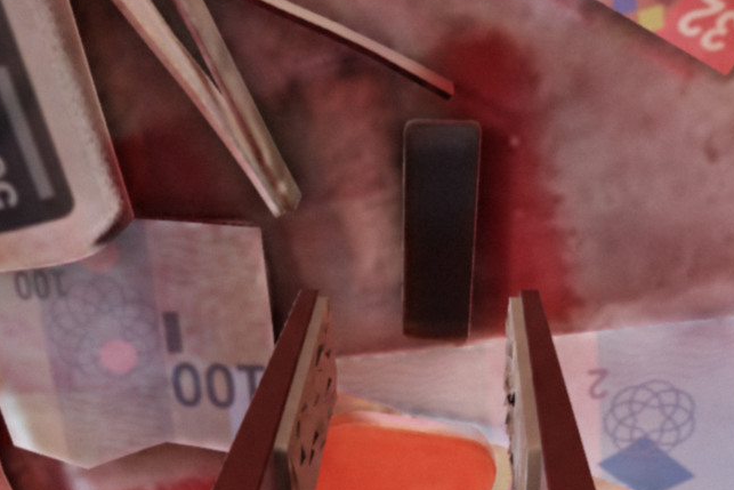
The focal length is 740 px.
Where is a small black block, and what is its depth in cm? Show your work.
Location: (434, 254)
Edges: (403, 229), (475, 231)
Size in pixels = √((475 − 403)² + (231 − 229)²) = 72 px
True size ≈ 1.7 cm
Depth = focal length × true size ÷ size in pixels = 740 × 1.7 ÷ 72 = 17.5 cm
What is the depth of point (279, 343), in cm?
12.5
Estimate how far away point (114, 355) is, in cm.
18.5
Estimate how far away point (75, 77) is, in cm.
14.5
